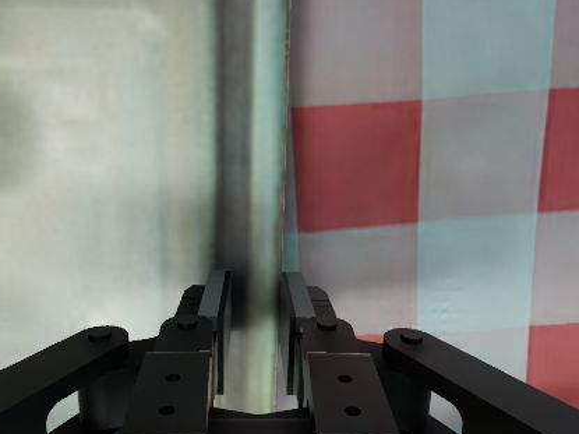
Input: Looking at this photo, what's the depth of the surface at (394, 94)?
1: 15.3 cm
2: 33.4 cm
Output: 1: 15.3 cm
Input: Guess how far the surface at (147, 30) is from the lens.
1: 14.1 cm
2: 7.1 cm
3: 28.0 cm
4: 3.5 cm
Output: 1: 14.1 cm
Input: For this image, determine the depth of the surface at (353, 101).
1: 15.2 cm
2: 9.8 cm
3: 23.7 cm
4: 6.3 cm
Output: 1: 15.2 cm
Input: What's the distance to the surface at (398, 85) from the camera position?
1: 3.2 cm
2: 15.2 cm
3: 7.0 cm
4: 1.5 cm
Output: 2: 15.2 cm
